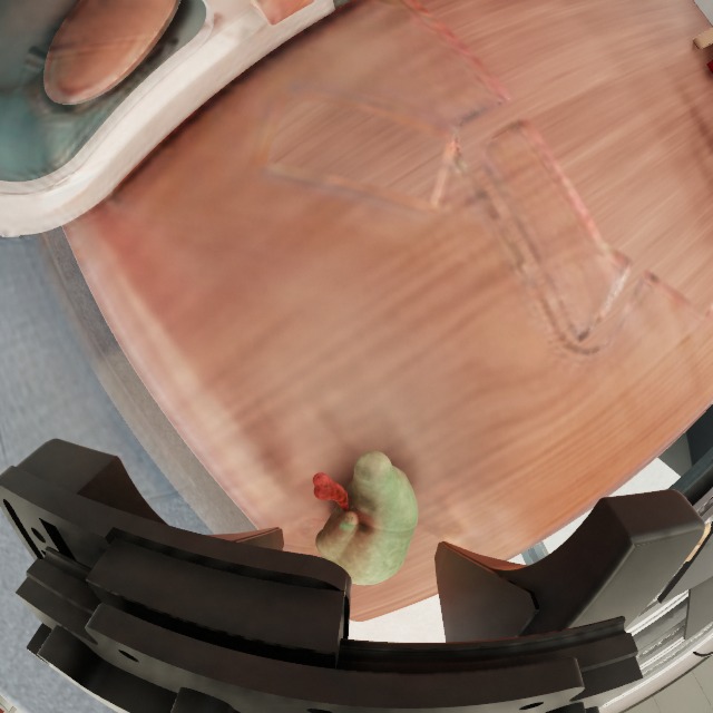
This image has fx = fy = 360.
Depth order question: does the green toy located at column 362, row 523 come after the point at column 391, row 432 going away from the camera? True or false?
False.

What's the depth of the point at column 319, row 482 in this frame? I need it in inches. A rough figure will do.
5 in.

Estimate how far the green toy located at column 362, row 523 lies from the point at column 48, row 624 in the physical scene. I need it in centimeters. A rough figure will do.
12 cm.

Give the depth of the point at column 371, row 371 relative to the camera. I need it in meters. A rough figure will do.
0.15 m.

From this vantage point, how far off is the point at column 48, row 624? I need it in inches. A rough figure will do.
1 in.

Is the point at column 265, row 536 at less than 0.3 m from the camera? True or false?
True.

